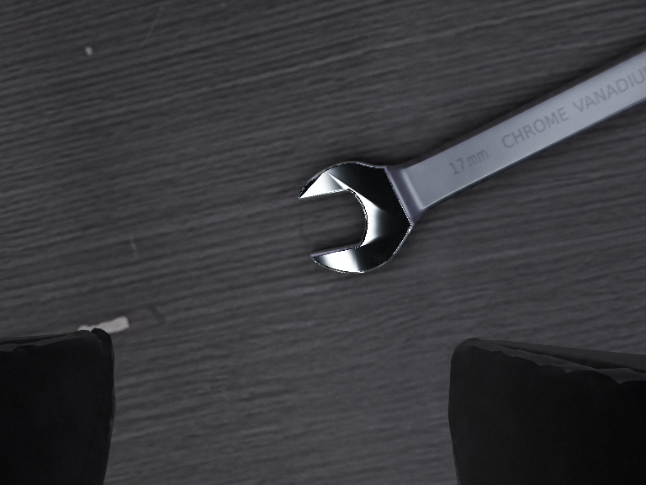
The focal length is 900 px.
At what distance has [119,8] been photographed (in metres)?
0.286

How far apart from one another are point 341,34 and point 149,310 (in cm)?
10.7

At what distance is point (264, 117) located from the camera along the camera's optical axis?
0.926 feet

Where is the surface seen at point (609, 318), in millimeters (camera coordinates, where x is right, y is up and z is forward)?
(87, -23, 273)

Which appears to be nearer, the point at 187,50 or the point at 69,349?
the point at 69,349

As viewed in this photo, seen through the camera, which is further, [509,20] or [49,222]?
[49,222]

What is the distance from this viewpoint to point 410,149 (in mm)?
277

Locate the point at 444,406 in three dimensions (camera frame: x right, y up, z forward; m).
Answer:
(0.038, -0.051, 0.283)

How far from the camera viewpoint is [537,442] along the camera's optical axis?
7.0 centimetres

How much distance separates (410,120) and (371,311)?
0.198ft

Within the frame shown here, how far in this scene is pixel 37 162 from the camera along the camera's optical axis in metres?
0.294

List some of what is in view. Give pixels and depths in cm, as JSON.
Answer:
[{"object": "silver wrench", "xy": [608, 87], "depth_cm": 26.1}]

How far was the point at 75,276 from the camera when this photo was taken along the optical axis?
0.971ft

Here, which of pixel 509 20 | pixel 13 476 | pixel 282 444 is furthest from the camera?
pixel 282 444

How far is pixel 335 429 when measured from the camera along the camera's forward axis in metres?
0.288

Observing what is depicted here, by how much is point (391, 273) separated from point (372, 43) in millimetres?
71

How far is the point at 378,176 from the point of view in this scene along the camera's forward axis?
0.272 meters

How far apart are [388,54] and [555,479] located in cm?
22.3
